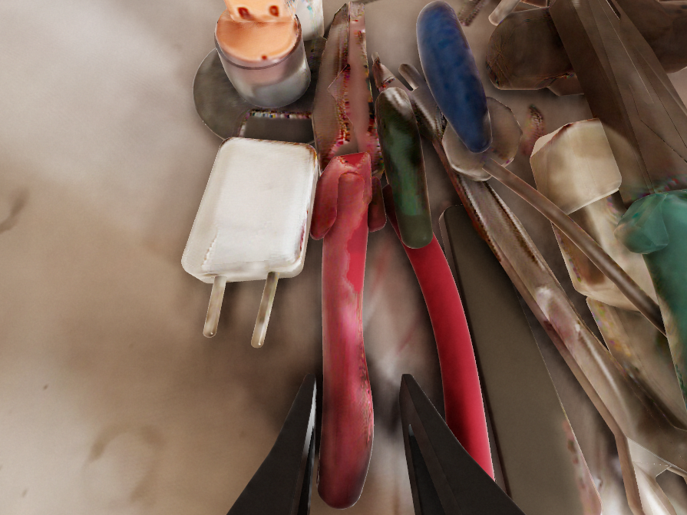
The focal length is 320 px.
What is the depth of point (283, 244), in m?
0.12
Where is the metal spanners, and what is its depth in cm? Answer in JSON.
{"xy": [640, 440], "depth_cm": 10.6}
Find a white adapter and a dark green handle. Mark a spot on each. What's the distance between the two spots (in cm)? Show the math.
White adapter: pixel (234, 206), depth ≈ 12.4 cm
Dark green handle: pixel (395, 146), depth ≈ 13.6 cm
Difference in the image plane ≈ 7.0 cm
Depth difference = 13.6 − 12.4 = 1.2 cm
Distance = √(difference in the image plane² + depth difference²) = √(7.0² + 1.2²) = 7.1 cm
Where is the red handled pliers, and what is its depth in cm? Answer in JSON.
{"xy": [345, 170], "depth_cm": 13.2}
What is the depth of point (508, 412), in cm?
10.9
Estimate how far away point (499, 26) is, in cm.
16.1
